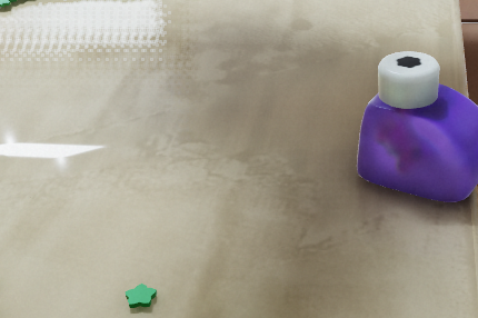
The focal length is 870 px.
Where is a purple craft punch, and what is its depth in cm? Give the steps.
Position in the image: (395, 147)
Edge pixels: (411, 194), (441, 84)
Size in the image = √((441 − 411)² + (194 − 84)²) = 114 px
Real size ≈ 3.0 cm
Depth = focal length × real size / size in the image = 870 × 3.0 / 114 = 22.9 cm
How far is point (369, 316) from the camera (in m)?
0.19
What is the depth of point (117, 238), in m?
0.22
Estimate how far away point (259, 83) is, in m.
0.28
